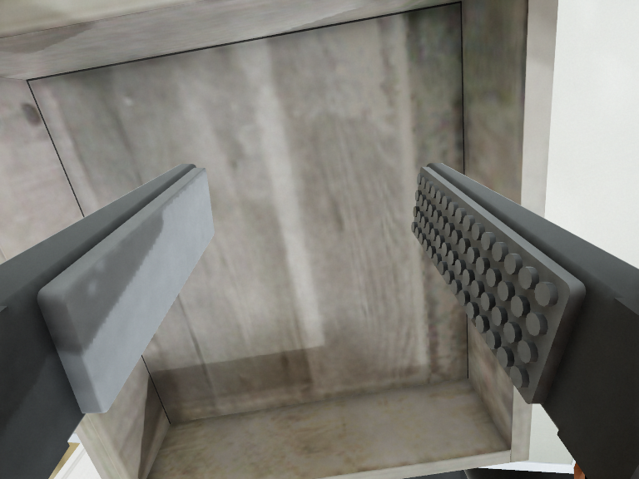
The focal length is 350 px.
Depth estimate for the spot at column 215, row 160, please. 23 cm
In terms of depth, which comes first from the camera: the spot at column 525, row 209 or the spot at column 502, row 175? The spot at column 525, row 209
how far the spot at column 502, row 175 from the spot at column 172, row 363 27 cm
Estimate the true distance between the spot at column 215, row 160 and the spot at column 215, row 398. 20 cm
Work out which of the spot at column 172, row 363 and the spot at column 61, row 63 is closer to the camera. The spot at column 61, row 63
